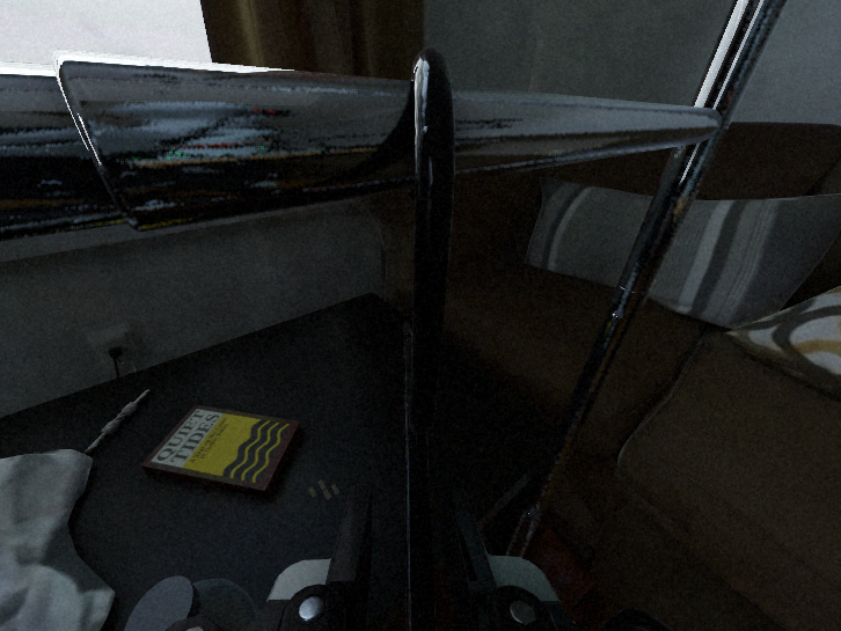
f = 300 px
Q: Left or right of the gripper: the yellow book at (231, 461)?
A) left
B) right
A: A
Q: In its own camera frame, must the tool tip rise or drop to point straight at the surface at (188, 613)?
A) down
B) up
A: A
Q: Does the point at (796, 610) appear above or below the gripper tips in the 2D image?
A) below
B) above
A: A
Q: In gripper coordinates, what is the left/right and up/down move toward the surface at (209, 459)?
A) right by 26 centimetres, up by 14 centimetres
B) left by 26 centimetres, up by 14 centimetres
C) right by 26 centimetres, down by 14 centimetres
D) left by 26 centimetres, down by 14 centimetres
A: D
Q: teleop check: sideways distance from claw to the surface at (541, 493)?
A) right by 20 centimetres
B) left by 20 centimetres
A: A
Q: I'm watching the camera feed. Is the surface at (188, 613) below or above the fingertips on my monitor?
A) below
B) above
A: A
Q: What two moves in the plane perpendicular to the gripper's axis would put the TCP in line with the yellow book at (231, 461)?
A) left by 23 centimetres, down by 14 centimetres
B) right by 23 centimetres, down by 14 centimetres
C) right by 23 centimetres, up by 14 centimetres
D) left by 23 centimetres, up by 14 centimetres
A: A
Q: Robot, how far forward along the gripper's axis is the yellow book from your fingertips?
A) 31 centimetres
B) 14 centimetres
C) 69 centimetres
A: A
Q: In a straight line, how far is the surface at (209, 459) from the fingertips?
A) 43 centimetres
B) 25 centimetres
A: A
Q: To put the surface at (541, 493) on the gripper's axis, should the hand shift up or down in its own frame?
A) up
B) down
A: B
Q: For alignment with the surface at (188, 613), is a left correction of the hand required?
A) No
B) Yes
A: B
